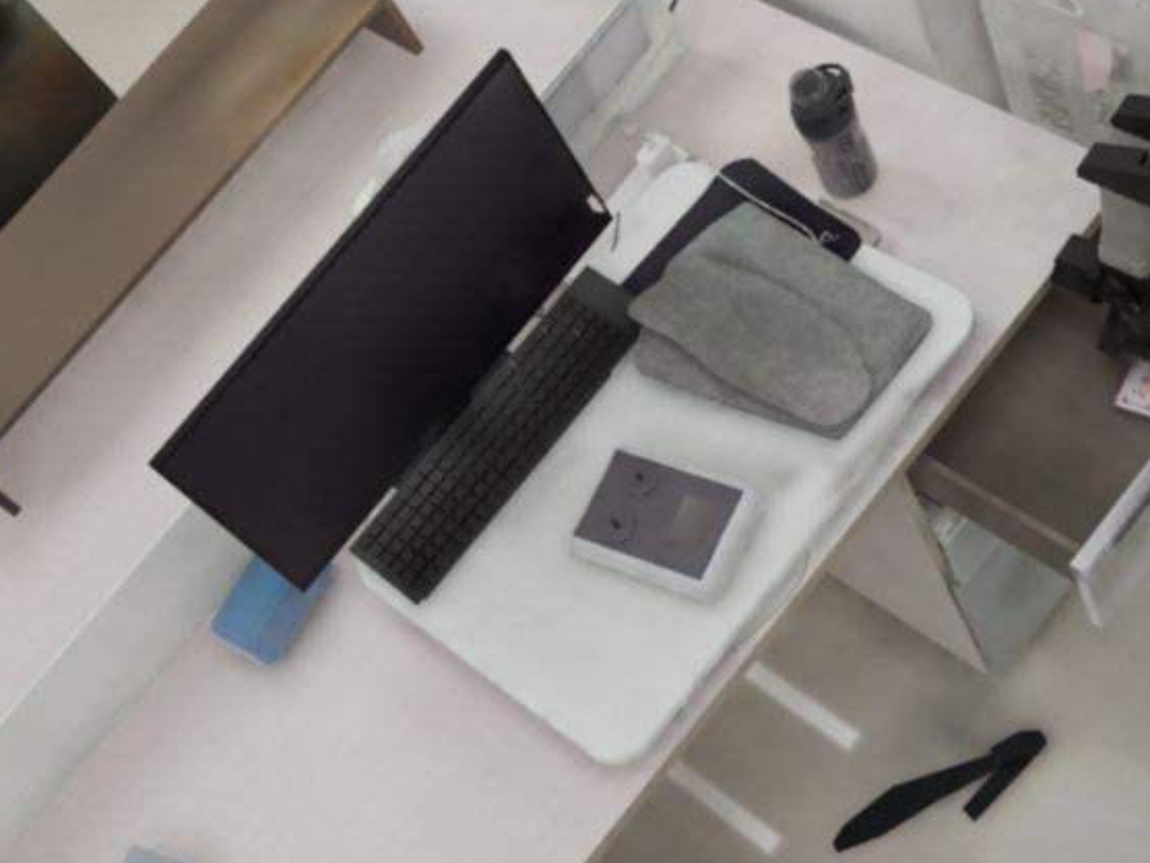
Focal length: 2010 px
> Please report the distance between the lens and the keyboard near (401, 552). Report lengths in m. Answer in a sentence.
The photo places the keyboard near (401, 552) at a depth of 2.30 meters.
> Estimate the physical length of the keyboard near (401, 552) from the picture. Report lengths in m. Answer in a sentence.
Measured end to end, the keyboard near (401, 552) is approximately 0.44 meters.
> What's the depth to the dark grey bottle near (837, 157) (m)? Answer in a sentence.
The photo places the dark grey bottle near (837, 157) at a depth of 2.33 meters.
